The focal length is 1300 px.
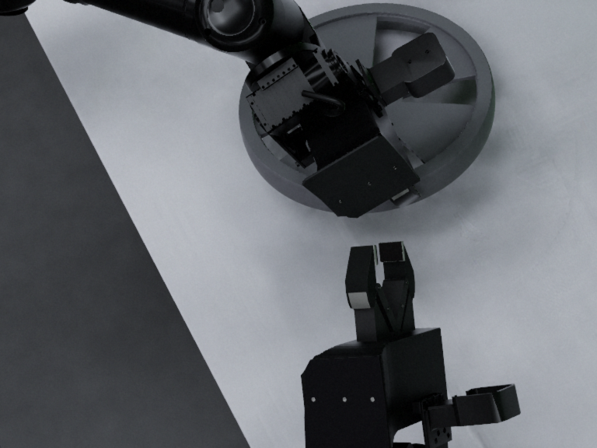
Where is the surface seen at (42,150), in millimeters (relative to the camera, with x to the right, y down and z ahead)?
(-465, -133, 2367)

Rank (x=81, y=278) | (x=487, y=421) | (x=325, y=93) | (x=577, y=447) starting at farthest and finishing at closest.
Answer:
(x=81, y=278)
(x=577, y=447)
(x=325, y=93)
(x=487, y=421)

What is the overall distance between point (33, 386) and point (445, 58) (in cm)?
122.5

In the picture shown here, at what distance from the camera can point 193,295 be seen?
4.870 feet

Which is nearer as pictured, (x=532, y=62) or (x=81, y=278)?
(x=532, y=62)

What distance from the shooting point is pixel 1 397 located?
221.4 centimetres

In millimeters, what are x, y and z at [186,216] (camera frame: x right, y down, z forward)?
(-131, -9, 1518)

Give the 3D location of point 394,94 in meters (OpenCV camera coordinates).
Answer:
(0.093, -0.125, 1.252)

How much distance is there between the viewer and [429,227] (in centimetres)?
148.6

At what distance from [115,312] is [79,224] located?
17.9 centimetres

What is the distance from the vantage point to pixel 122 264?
227.7 cm

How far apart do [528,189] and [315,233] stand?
0.250 meters

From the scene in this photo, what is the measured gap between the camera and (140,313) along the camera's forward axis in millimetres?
2243

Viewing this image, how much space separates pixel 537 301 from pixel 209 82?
472 millimetres

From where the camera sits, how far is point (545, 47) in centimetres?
155.0

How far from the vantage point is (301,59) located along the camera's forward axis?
1250mm

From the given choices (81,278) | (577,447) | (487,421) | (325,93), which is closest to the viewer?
(487,421)

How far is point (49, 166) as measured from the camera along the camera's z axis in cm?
235.4

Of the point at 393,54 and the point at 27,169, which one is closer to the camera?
the point at 393,54

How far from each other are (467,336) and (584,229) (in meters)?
0.182

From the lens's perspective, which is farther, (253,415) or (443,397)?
(253,415)

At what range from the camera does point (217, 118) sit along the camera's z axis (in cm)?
155.8

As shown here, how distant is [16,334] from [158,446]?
0.324 meters
